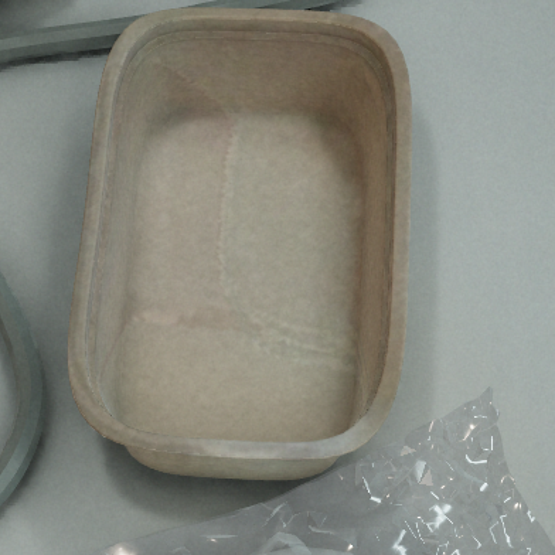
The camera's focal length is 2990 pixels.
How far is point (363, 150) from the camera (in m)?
1.071
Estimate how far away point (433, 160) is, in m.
1.084
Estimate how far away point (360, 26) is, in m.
1.056
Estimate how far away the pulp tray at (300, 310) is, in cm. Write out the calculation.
True size ≈ 11.0 cm
Edge pixels: (81, 236), (408, 250)
Size in pixels = √((408 - 81)² + (250 - 236)²) = 327 px
Depth = focal length · true size / size in pixels = 2990 · 11.0 / 327 = 100.6 cm
